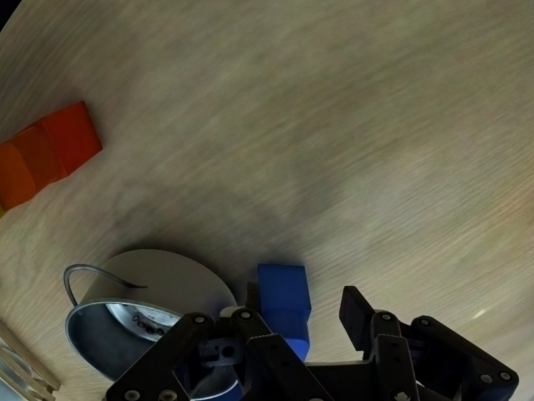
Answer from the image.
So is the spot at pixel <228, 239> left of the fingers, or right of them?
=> Left.
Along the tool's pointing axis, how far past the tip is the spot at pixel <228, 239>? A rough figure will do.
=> 2 cm.
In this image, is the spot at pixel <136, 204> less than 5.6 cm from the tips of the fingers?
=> Nope.
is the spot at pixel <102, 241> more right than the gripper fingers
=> Nope.
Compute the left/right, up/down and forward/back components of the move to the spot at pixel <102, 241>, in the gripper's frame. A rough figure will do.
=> Left: 13 cm / up: 3 cm / forward: 2 cm.
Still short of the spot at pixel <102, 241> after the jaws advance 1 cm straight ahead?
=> Yep.
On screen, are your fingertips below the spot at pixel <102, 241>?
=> Yep.
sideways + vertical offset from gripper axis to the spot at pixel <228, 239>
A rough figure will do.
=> Left: 4 cm / up: 3 cm.
